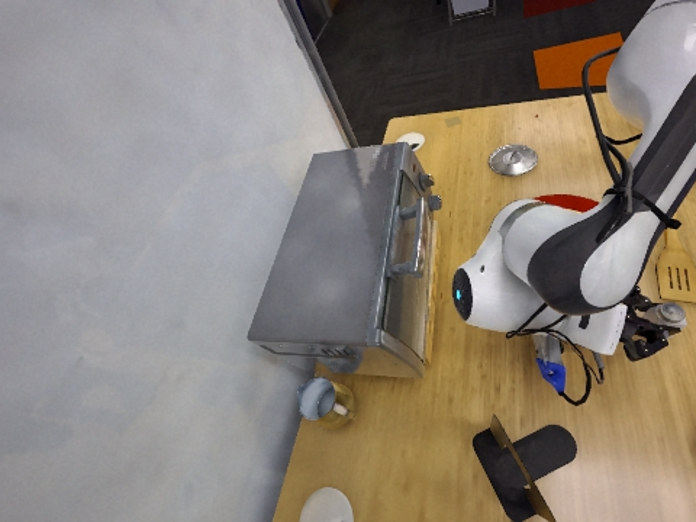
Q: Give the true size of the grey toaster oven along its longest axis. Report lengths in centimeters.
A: about 40.5 centimeters
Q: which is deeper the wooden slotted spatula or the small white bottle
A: the wooden slotted spatula
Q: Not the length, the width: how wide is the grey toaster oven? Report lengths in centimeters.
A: about 26.5 centimeters
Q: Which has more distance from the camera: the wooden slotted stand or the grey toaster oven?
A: the wooden slotted stand
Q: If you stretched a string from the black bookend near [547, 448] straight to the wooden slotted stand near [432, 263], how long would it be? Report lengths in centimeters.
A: about 35.8 centimeters
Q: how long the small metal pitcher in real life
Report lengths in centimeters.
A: about 11.2 centimeters
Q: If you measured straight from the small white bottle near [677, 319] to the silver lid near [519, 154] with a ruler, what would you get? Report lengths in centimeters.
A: about 52.0 centimeters
